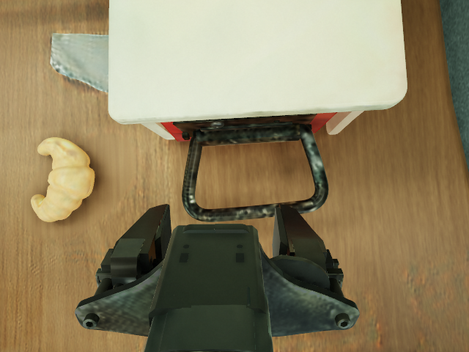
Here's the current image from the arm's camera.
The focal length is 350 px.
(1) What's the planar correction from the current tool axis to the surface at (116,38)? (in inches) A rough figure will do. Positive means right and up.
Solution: -2, 4
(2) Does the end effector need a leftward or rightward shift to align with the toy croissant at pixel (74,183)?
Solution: left
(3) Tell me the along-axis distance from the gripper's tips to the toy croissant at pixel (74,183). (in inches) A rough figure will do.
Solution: 3
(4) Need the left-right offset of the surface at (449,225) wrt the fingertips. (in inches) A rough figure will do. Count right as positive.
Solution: 7
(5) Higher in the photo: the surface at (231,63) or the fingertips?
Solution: the surface at (231,63)
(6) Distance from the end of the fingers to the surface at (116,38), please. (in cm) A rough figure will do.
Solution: 11
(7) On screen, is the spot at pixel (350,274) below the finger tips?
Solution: yes
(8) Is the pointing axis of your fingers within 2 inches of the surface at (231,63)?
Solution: no
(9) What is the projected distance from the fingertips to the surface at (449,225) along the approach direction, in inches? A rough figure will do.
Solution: 3
